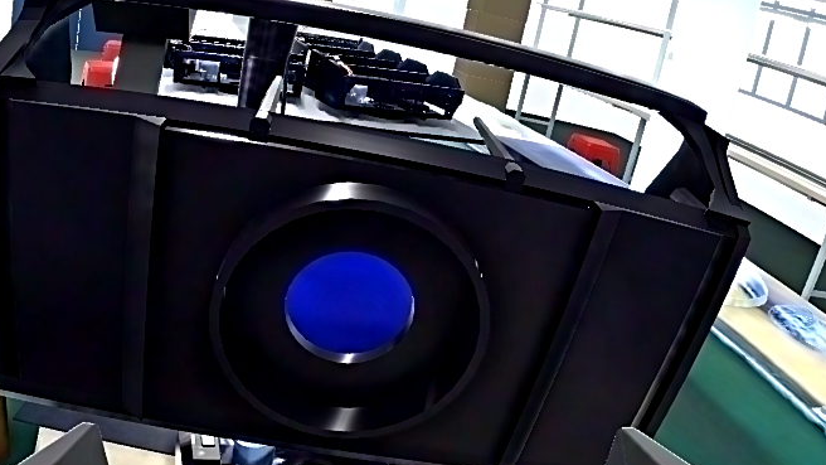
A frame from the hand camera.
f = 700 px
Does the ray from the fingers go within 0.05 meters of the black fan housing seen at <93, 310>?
No.
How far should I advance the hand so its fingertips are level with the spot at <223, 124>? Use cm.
Around 4.8 centimeters forward.
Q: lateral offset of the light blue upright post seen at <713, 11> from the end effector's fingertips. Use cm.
Maybe 22.7 centimeters to the right.
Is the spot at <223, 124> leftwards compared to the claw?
Yes.
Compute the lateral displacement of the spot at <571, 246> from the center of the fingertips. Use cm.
For the spot at <571, 246>: 4.7 centimeters to the right.
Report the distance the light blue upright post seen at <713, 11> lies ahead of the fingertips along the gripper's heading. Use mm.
333 millimeters ahead.
